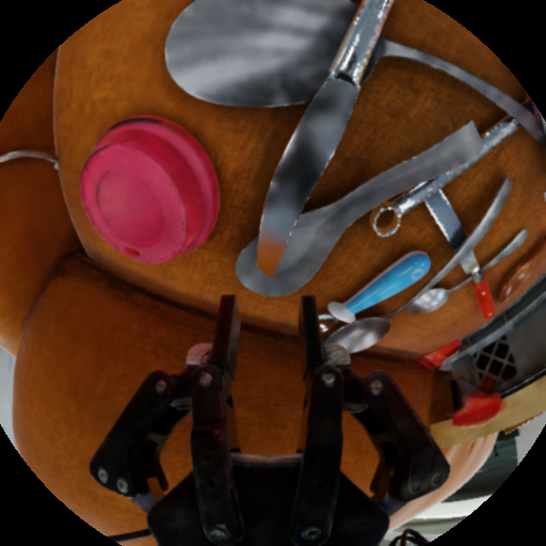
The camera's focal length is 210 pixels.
The depth of the blue handled utensil at (416,268) is 11.8cm.
The depth of the silver table knife at (332,102) is 6.0cm.
The depth of the steel spoon at (328,222) is 11.6cm.
The depth of the spot at pixel (225,209) is 11.9cm.
The depth of the spot at pixel (126,98) is 6.8cm.
The depth of the spot at pixel (468,368) is 20.1cm.
The Euclidean distance from the blue handled utensil at (416,268) to the steel spoon at (328,222) measures 6.7cm.
From the lens, the spot at pixel (147,245) is about 11.4cm away.
